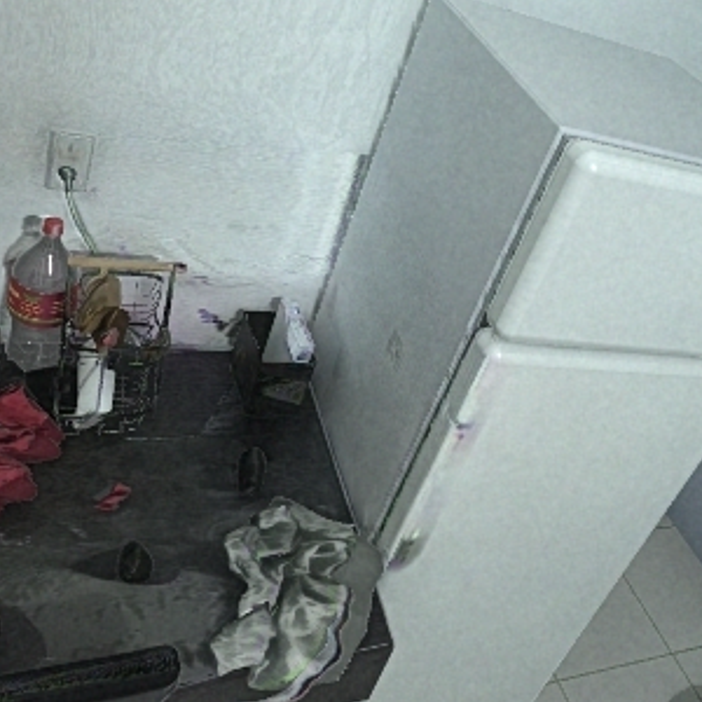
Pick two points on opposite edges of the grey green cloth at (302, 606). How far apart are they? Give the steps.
Physical size: about 21.5 cm
Endpoints: (241, 599), (369, 614)
Apparent size = sqrt((369 - 241)^2 + (614 - 599)^2) = 129 px
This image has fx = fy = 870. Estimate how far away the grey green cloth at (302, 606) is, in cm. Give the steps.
Distance = focal length * physical size / apparent size = 870 * 21.5 / 129 = 145.0 cm
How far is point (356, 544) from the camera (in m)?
1.54
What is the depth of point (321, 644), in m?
1.41
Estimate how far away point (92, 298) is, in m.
1.58
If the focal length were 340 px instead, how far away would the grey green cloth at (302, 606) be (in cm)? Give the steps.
Distance = focal length * physical size / apparent size = 340 * 21.5 / 129 = 56.7 cm
